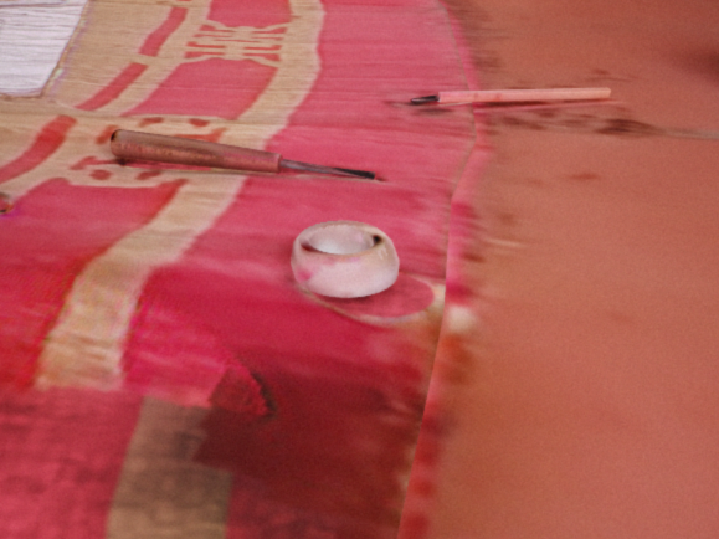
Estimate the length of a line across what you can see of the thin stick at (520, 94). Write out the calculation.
True span ≈ 15.1 cm
Opposite edges: (418, 97), (609, 93)
Span in the image = √((609 - 418)² + (97 - 93)²) = 191 px
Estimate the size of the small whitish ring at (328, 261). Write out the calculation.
True span ≈ 5.0 cm
Opposite edges: (292, 254), (399, 264)
Span in the image = √((399 - 292)² + (264 - 254)²) = 107 px
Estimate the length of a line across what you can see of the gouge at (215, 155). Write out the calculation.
True span ≈ 16.5 cm
Opposite edges: (110, 142), (374, 175)
Span in the image = √((374 - 110)² + (175 - 142)²) = 266 px
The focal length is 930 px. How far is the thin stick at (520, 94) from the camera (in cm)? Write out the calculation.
Depth = focal length · true span / span in the image = 930 · 15.1 / 191 = 73.5 cm
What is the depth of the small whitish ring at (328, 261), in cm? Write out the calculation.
Depth = focal length · true span / span in the image = 930 · 5.0 / 107 = 43.5 cm
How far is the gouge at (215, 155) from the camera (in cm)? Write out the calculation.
Depth = focal length · true span / span in the image = 930 · 16.5 / 266 = 57.7 cm
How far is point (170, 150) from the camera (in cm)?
57.3
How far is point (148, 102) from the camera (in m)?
0.704
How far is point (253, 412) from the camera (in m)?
0.357
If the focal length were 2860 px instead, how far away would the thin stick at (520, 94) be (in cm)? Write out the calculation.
Depth = focal length · true span / span in the image = 2860 · 15.1 / 191 = 226.1 cm
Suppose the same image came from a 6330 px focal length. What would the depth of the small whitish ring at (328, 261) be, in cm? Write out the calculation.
Depth = focal length · true span / span in the image = 6330 · 5.0 / 107 = 295.8 cm
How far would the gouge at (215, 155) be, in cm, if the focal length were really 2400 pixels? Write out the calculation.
Depth = focal length · true span / span in the image = 2400 · 16.5 / 266 = 148.9 cm
